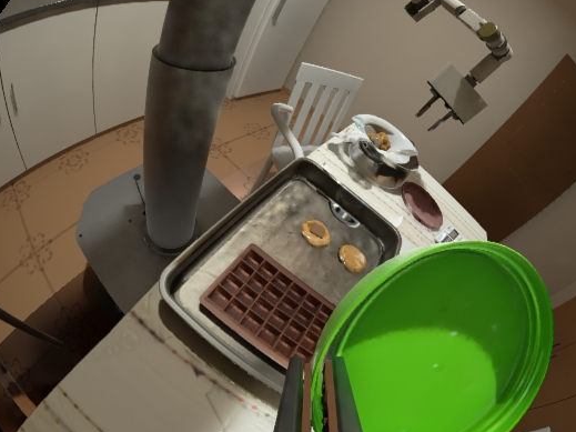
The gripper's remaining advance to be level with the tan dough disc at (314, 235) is 416 millimetres.
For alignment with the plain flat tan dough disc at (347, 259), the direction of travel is right.
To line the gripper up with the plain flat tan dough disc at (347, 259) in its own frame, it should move 65 millimetres right and 85 millimetres down.
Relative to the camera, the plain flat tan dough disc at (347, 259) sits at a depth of 499 millimetres.
